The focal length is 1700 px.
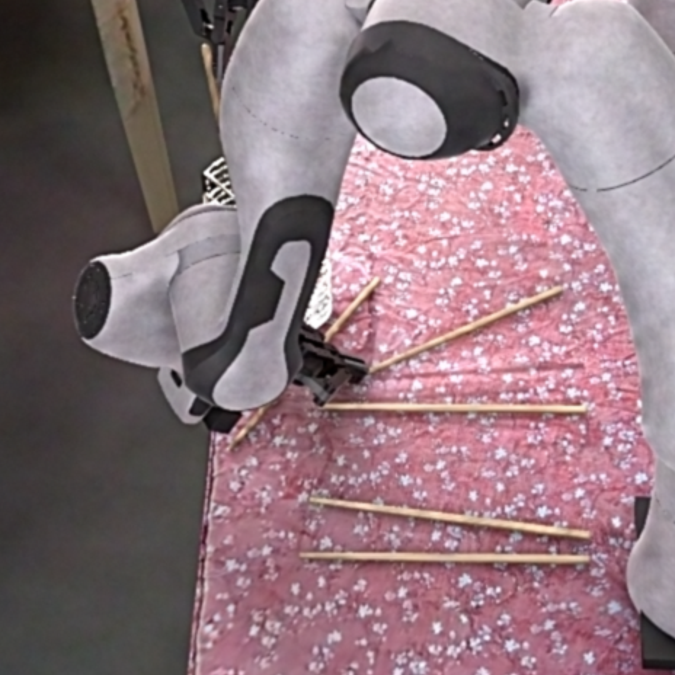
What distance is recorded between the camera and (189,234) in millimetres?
1450

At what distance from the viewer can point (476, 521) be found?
1.595 m

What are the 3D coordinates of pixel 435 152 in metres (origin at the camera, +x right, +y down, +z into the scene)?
(0.065, -0.123, 1.124)

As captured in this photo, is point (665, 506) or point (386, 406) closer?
point (665, 506)

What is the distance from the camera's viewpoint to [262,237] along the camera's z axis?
1.291 meters

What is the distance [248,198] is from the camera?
50.72 inches

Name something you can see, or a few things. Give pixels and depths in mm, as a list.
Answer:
- wooden chopstick [458, 559]: 1570 mm

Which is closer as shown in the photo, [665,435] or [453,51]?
[453,51]

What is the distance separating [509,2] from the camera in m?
1.132

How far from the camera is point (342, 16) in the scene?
1175 mm

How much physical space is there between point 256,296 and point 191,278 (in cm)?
11.7

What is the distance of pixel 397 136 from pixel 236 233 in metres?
0.361

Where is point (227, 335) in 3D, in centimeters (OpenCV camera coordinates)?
(-8.8, -0.2, 137.5)

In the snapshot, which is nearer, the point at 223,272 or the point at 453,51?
the point at 453,51

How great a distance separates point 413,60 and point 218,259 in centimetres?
39.6

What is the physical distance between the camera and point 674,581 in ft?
4.756

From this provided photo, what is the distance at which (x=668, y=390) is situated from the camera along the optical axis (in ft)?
3.934

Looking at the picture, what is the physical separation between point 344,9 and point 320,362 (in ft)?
1.765
